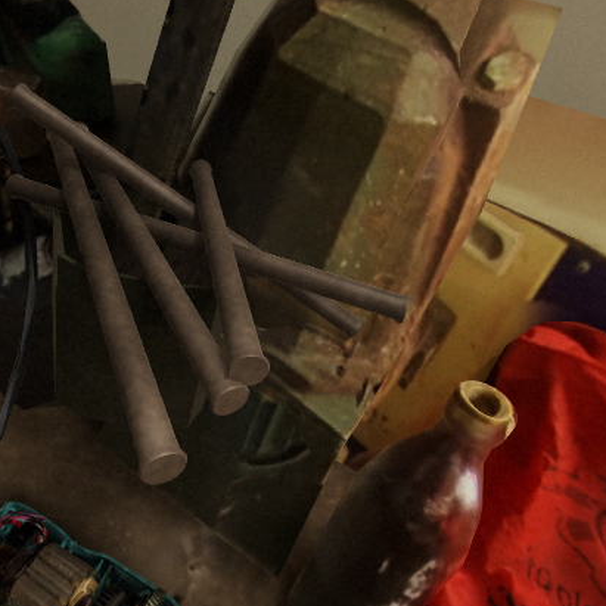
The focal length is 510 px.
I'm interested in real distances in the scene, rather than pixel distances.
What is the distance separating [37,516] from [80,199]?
11.42 inches

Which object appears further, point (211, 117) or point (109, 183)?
point (211, 117)

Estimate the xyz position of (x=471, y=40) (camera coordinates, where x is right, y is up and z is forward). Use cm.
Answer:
(8.1, 13.6, 26.4)

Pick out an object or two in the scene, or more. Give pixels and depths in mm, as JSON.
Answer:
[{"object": "dark glass bottle", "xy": [376, 580], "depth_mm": 318}, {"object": "flat metal bar", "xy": [186, 59], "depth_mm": 202}]

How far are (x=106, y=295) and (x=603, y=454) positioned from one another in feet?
1.167

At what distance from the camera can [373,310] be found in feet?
0.652

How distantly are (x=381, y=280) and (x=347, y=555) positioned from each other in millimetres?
171

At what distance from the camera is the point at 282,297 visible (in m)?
0.283

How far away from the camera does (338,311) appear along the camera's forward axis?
24.5cm

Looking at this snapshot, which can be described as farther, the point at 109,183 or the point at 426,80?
the point at 426,80

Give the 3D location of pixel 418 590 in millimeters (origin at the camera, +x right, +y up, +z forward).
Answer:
(60, -161, 316)

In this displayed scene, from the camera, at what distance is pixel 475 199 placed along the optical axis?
0.911 ft

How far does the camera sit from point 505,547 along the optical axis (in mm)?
382

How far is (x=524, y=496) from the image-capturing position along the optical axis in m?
0.390

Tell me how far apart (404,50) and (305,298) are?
11.9 centimetres

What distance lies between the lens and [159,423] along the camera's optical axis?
0.120m

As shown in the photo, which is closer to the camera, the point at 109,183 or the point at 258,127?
the point at 109,183

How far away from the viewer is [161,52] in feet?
0.667
